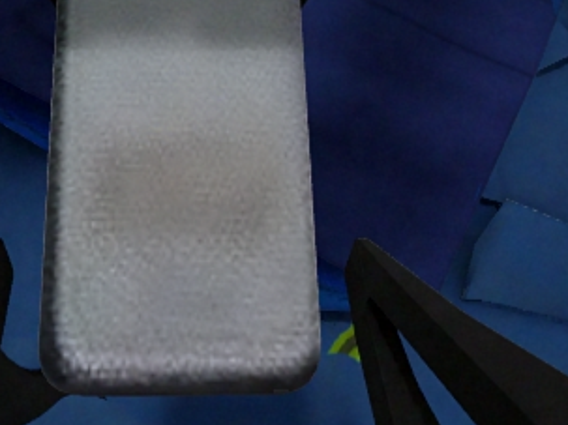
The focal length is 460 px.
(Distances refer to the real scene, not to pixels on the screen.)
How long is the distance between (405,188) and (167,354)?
0.20 meters

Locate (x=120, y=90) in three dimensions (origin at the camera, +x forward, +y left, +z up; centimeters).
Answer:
(11.5, 4.5, 3.3)

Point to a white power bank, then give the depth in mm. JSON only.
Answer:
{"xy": [220, 83], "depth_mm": 121}

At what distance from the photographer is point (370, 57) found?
11.20 inches

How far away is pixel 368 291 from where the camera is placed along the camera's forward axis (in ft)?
0.38

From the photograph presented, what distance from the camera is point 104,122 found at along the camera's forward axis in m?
0.11

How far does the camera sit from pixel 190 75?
120 mm

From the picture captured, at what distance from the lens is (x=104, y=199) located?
11.0 cm

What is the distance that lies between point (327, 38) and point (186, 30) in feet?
0.57

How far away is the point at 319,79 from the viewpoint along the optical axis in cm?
27.5

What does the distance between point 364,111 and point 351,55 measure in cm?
3.6

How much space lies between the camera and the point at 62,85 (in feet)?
0.36

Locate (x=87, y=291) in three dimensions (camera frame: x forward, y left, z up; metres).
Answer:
(0.106, 0.049, -0.019)

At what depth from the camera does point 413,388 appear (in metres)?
0.11
